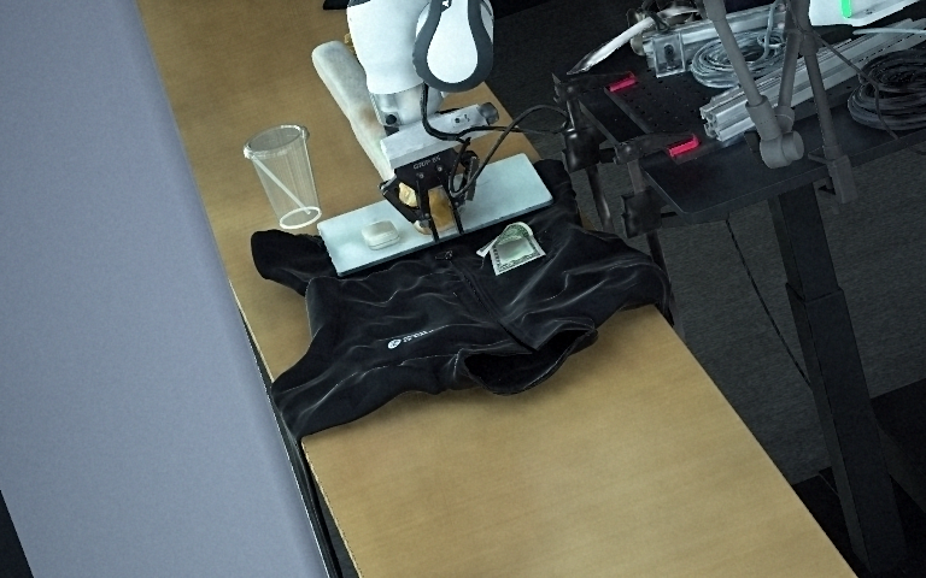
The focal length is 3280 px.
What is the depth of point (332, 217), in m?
4.560
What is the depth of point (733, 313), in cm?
553.6
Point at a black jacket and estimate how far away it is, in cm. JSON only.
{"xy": [375, 330], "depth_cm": 411.1}
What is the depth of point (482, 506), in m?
3.707
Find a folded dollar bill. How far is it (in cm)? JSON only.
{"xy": [505, 248], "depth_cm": 423.8}
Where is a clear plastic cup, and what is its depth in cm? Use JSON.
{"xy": [289, 198], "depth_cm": 453.0}
